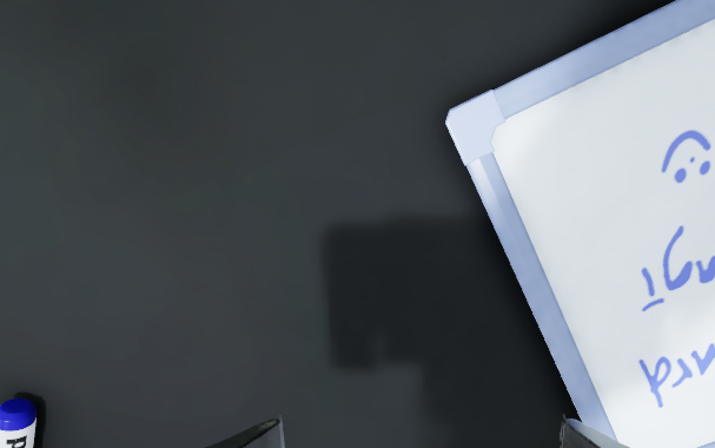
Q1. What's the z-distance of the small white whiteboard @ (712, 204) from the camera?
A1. 20.3 centimeters.

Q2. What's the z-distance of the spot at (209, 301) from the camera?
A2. 25.1 centimeters.

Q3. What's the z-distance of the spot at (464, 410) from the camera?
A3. 24.9 centimeters.

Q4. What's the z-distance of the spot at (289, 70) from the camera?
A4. 22.0 centimeters.

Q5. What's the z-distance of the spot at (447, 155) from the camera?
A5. 22.0 centimeters.

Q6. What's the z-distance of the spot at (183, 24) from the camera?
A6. 22.2 centimeters.

